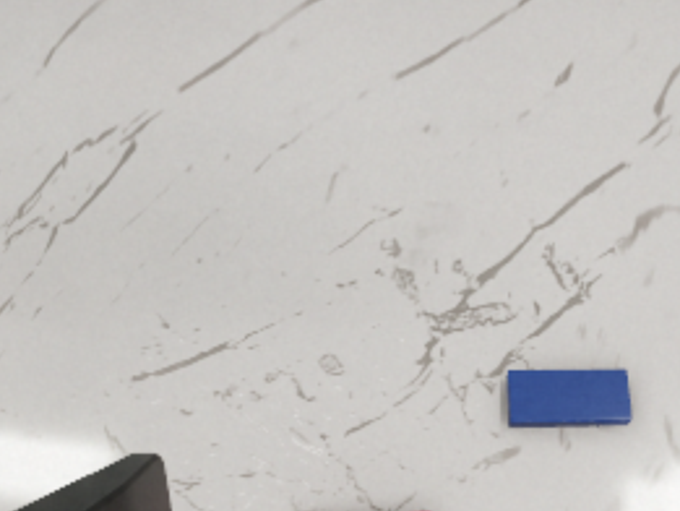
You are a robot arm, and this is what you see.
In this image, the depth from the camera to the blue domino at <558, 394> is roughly 0.281 metres.
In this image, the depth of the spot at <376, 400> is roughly 0.294 metres.
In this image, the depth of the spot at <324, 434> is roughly 0.290 metres.
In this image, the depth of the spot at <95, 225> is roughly 0.343 metres.
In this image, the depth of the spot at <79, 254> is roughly 0.337 metres.
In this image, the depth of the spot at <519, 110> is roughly 0.350 metres.
